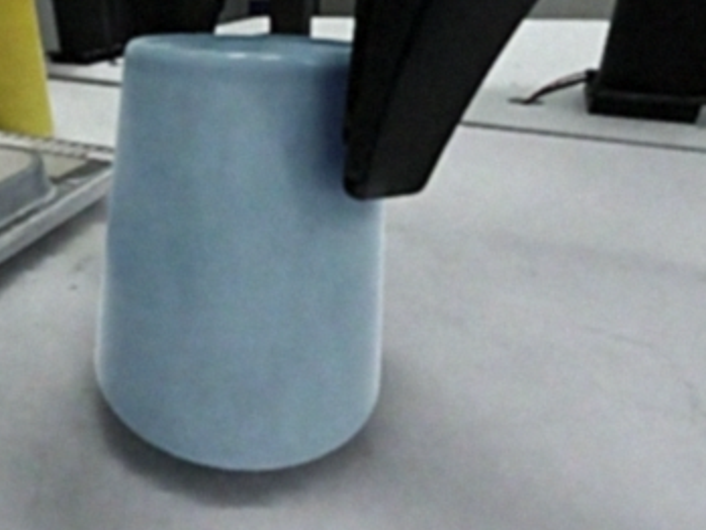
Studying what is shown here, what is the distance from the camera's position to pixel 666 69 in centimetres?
38.1

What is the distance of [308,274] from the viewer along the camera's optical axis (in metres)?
0.091

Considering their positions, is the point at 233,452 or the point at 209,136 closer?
the point at 209,136

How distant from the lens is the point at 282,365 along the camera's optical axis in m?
0.096

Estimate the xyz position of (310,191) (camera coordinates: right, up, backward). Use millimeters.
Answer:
(-8, 13, -85)

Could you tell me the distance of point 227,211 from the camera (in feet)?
0.265

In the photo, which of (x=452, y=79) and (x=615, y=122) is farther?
(x=615, y=122)

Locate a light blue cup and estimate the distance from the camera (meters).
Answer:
(191, 298), 0.087 meters

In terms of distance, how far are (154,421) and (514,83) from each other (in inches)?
18.85

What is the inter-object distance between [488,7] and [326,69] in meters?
0.024

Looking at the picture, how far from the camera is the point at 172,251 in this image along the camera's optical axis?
0.084 m

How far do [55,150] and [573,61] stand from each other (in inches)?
22.55

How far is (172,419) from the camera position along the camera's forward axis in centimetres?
9.7

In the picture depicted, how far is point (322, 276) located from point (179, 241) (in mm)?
28

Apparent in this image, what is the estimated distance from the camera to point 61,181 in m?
0.175

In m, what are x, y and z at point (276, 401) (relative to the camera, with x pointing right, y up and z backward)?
(-0.016, -0.026, -0.099)

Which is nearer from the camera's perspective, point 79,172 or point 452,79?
point 452,79

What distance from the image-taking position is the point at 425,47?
0.069 meters
